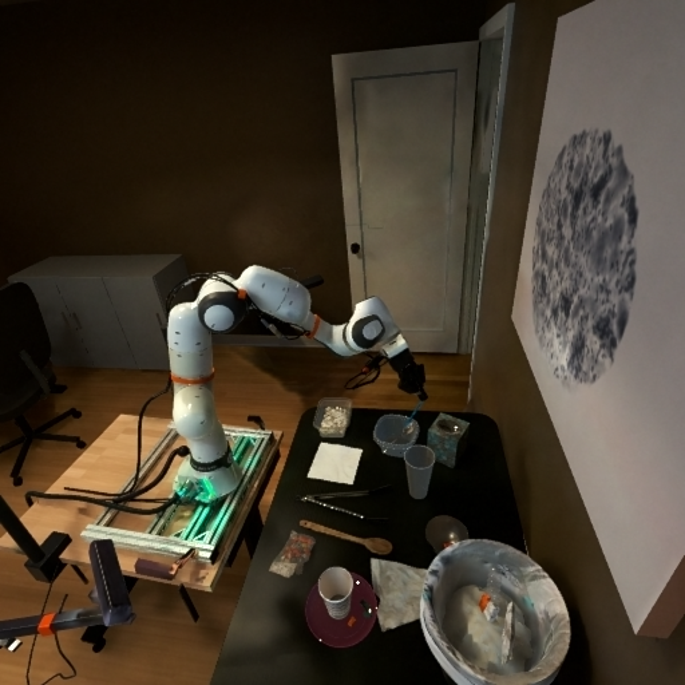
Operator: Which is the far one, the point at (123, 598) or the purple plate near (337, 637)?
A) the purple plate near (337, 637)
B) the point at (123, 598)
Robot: A)
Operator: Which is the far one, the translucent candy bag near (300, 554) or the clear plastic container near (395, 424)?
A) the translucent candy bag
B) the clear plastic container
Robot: B)
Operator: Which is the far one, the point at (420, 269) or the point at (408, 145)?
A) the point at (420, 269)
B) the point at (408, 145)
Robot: A)
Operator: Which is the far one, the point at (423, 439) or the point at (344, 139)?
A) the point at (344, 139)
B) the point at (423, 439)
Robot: A)
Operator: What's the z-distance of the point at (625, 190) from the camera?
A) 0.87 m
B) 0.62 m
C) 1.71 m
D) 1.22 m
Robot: B)
